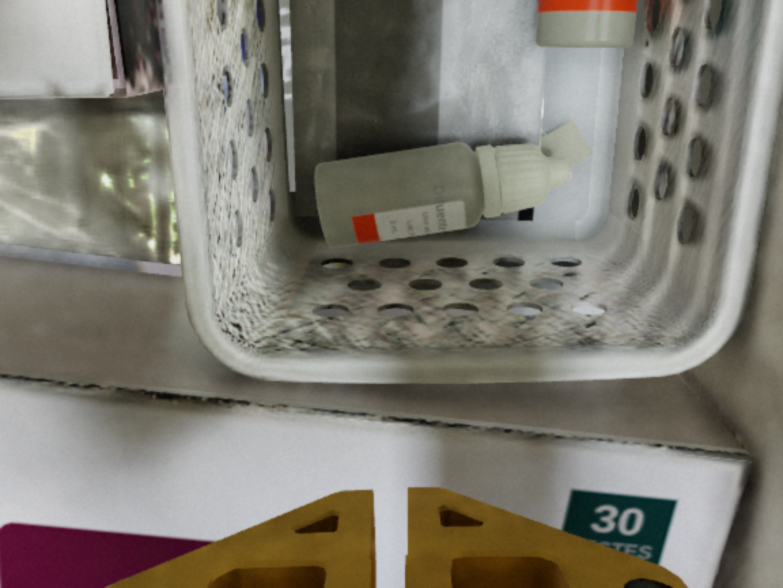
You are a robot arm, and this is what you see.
The small white basket at (230, 294) is positioned to the gripper's left.
From the end effector fingertips to the dropper bottle at (412, 185) it is 108mm.
Point (89, 166) is located 162mm from the end effector's fingertips.
